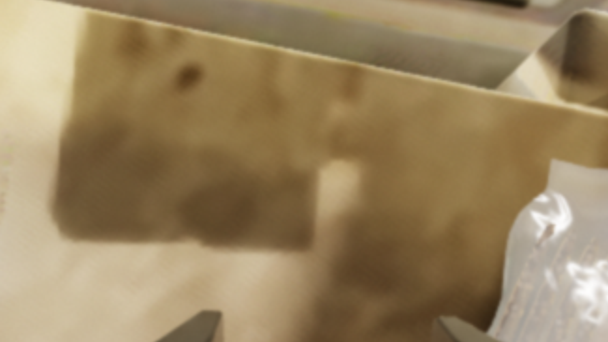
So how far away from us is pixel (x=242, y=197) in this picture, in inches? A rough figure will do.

6 inches

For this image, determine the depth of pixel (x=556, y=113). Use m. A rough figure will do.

0.15 metres

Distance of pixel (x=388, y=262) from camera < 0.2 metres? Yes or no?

Yes

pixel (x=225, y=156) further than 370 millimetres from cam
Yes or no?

No

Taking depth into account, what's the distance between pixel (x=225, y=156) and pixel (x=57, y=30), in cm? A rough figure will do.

6 centimetres

